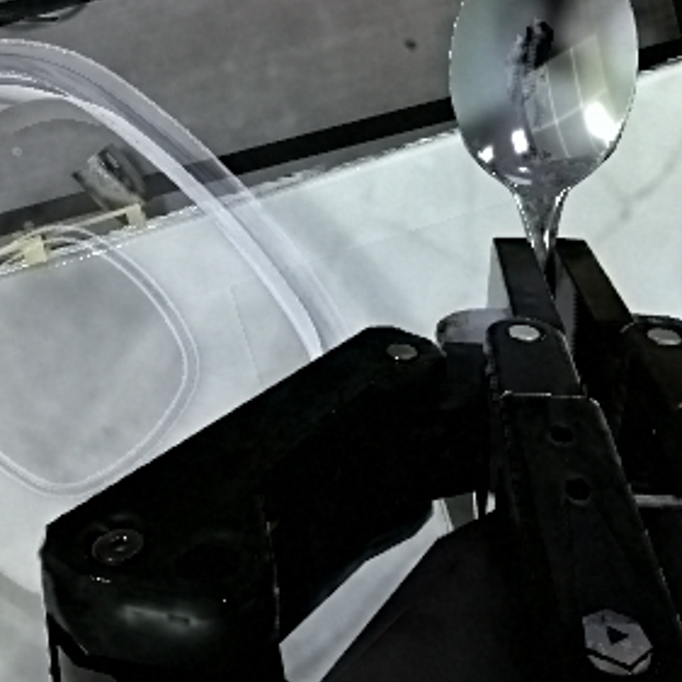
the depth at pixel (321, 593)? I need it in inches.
Pixel (321, 593) sits about 4.6 in away.

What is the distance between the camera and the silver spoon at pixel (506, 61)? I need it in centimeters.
It's roughly 16.3 cm from the lens.

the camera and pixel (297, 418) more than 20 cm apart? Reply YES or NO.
NO

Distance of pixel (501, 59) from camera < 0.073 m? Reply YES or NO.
NO

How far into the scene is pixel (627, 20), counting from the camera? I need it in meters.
Depth: 0.154 m.

